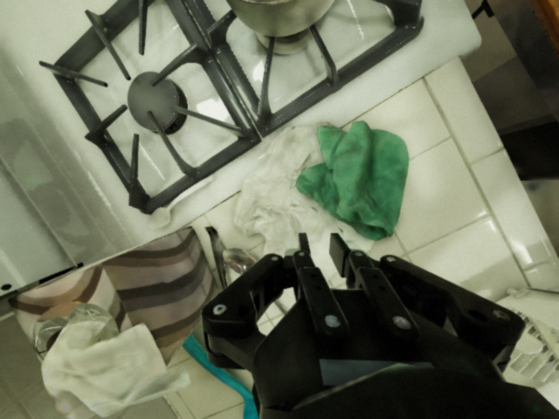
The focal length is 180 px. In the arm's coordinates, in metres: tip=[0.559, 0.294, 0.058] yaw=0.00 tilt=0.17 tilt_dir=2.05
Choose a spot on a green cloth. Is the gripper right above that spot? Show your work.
Green cloth: at (345, 180)
Spot straight below the gripper: (311, 224)
Offset right in the image ≈ 0.032 m
Offset up in the image ≈ 0.058 m
Image right, in the arm's axes = (cos(yaw), sin(yaw)) = (cos(0.00), sin(0.00)) = (1.000, 0.000)
Image up, in the arm's axes = (-sin(yaw), cos(yaw)) = (0.000, 1.000)
Move = offset right · image right + offset up · image up = 0.032 · (1.000, 0.000) + 0.058 · (0.000, 1.000) = (0.032, 0.058) m
Target = tip + move = (0.559, 0.294) + (0.032, 0.058) = (0.591, 0.352) m
Length of the move = √(0.032² + 0.058²) = 0.066 m
Lined up (within 0.02 m)? 0.066 ≥ 0.02, so no
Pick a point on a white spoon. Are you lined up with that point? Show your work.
White spoon: at (162, 221)
Spot straight below the gripper: (311, 224)
Offset right in the image ≈ -0.238 m
Offset up in the image ≈ -0.007 m
Image right, in the arm's axes = (cos(yaw), sin(yaw)) = (cos(0.00), sin(0.00)) = (1.000, 0.000)
Image up, in the arm's axes = (-sin(yaw), cos(yaw)) = (0.000, 1.000)
Move = offset right · image right + offset up · image up = -0.238 · (1.000, 0.000) + (-0.007) · (0.000, 1.000) = (-0.238, -0.007) m
Target = tip + move = (0.559, 0.294) + (-0.238, -0.007) = (0.321, 0.287) m
Length of the move = √((-0.238)² + (-0.007)²) = 0.238 m
Lined up (within 0.02 m)? 0.238 ≥ 0.02, so no
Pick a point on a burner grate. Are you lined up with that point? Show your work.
Burner grate: at (406, 30)
Spot straight below the gripper: (311, 224)
Offset right in the image ≈ 0.102 m
Offset up in the image ≈ 0.232 m
Image right, in the arm's axes = (cos(yaw), sin(yaw)) = (cos(0.00), sin(0.00)) = (1.000, 0.000)
Image up, in the arm's axes = (-sin(yaw), cos(yaw)) = (0.000, 1.000)
Move = offset right · image right + offset up · image up = 0.102 · (1.000, 0.000) + 0.232 · (0.000, 1.000) = (0.102, 0.232) m
Target = tip + move = (0.559, 0.294) + (0.102, 0.232) = (0.661, 0.526) m
Length of the move = √(0.102² + 0.232²) = 0.253 m
Lined up (within 0.02 m)? 0.253 ≥ 0.02, so no
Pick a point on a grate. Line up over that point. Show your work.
Grate: at (250, 139)
Spot straight below the gripper: (311, 224)
Offset right in the image ≈ -0.086 m
Offset up in the image ≈ 0.115 m
Image right, in the arm's axes = (cos(yaw), sin(yaw)) = (cos(0.00), sin(0.00)) = (1.000, 0.000)
Image up, in the arm's axes = (-sin(yaw), cos(yaw)) = (0.000, 1.000)
Move = offset right · image right + offset up · image up = -0.086 · (1.000, 0.000) + 0.115 · (0.000, 1.000) = (-0.086, 0.115) m
Target = tip + move = (0.559, 0.294) + (-0.086, 0.115) = (0.473, 0.409) m
Length of the move = √((-0.086)² + 0.115²) = 0.144 m
Lined up to begin with (within 0.02 m)? 0.144 ≥ 0.02, so no
